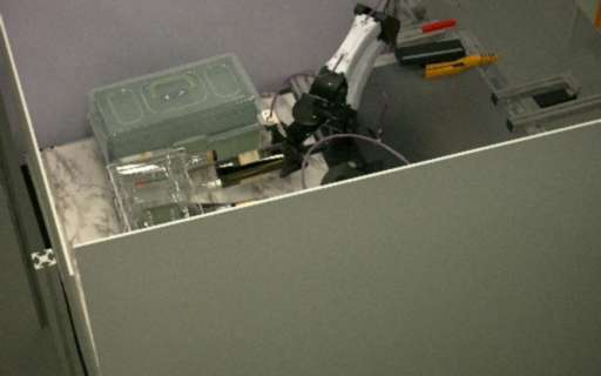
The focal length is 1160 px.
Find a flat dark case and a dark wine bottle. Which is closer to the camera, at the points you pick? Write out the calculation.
Flat dark case: at (425, 56), depth ≈ 330.4 cm
Dark wine bottle: at (255, 162), depth ≈ 293.3 cm
Compare the depths: 293.3 < 330.4
Answer: dark wine bottle
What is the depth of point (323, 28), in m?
3.247
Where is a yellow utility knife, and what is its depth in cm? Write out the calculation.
Location: (445, 68)
Edges: (416, 74), (497, 57)
Size in pixels = √((497 - 416)² + (74 - 57)²) = 83 px
Actual size ≈ 24.9 cm
Depth = focal length · actual size / size in pixels = 1160 · 24.9 / 83 = 348.0 cm
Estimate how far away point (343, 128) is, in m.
3.011
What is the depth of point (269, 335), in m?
2.011
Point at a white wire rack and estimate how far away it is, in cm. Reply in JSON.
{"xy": [121, 217], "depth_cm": 285.1}
